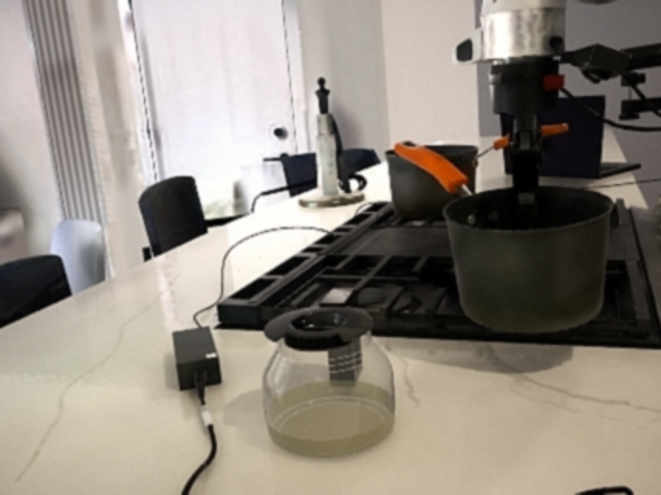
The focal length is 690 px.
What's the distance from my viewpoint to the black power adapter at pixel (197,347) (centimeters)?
77.8

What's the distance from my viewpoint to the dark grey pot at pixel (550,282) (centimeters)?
65.6

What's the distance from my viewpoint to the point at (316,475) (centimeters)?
56.1

